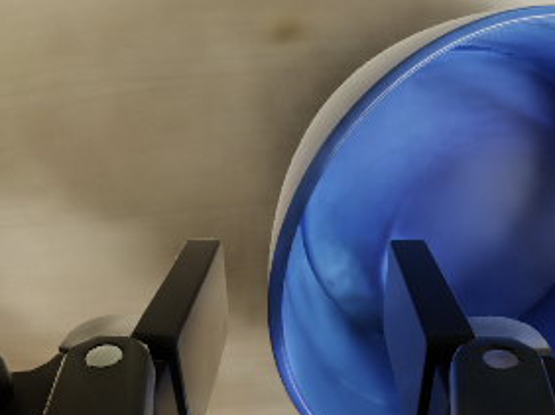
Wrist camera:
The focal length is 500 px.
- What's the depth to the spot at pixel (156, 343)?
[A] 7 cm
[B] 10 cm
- [A]
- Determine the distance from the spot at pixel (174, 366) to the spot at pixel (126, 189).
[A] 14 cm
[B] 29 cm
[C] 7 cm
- [C]
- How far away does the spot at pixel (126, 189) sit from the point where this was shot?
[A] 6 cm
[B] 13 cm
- [B]
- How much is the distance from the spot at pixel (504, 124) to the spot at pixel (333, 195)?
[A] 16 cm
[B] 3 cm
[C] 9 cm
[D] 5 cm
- [D]
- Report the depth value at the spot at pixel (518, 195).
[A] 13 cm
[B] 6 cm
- [A]
